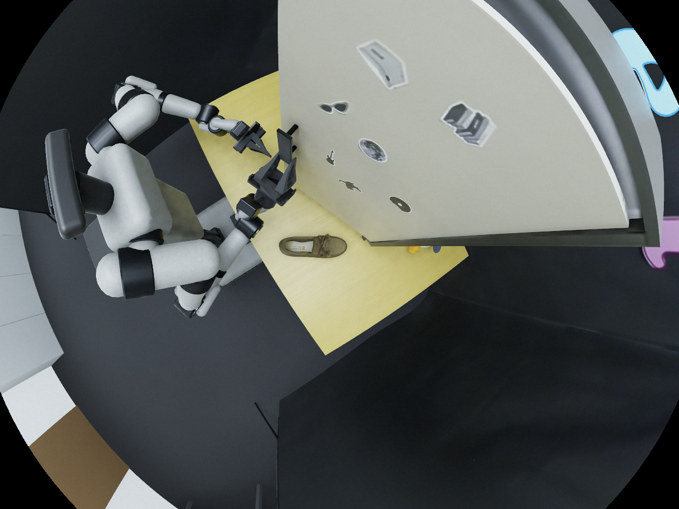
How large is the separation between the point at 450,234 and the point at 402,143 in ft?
0.667

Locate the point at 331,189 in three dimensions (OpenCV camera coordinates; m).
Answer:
(-0.019, -0.161, 0.610)

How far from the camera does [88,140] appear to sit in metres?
0.291

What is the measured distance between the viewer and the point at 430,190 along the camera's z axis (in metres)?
0.327

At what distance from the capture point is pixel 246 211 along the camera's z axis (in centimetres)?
47.5

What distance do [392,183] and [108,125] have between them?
1.873 ft

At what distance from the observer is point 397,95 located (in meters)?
0.203

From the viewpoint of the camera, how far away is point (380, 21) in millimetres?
131

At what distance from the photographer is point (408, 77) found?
174 mm

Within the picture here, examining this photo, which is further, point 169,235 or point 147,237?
point 169,235

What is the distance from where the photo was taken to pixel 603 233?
14.2 cm

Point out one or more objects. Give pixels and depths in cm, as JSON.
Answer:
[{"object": "brown shoe", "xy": [325, 250], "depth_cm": 91.7}]

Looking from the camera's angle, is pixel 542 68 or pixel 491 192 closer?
pixel 542 68

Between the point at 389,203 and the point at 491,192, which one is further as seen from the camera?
the point at 389,203

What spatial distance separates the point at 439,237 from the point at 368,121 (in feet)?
0.880

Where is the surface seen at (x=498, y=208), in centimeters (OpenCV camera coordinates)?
(18.6, -5.3, 25.4)

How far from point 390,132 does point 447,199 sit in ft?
0.400

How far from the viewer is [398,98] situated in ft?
0.679
